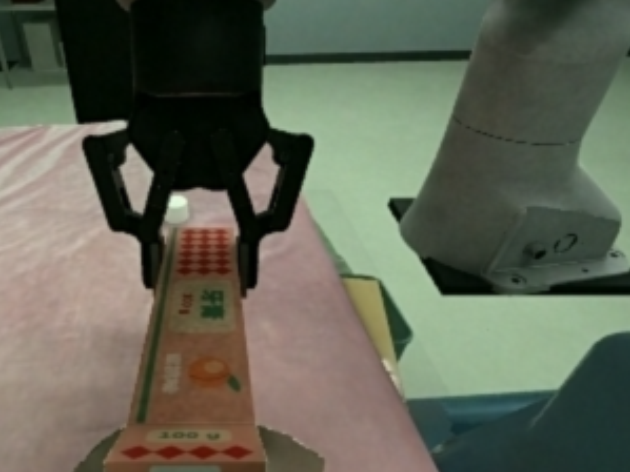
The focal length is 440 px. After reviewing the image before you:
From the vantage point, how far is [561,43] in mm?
400

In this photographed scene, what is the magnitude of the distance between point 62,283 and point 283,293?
0.748 feet

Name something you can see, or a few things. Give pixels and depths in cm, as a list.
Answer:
- toothpaste carton (152, 456): 11.9 cm

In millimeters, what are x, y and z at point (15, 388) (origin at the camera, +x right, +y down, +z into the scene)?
(-242, 123, 301)

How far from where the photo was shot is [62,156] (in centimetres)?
61.6

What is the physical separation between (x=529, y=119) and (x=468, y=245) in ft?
0.42

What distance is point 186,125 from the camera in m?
0.24

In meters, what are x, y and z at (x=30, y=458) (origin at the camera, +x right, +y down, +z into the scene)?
(-0.201, 0.156, 0.264)

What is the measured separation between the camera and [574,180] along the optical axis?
481 mm

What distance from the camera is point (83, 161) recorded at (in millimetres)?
614

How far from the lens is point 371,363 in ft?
1.29

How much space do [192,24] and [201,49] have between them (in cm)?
1.2

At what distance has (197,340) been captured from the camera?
0.631 ft

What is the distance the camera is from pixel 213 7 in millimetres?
210

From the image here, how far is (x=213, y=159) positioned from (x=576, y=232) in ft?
1.30
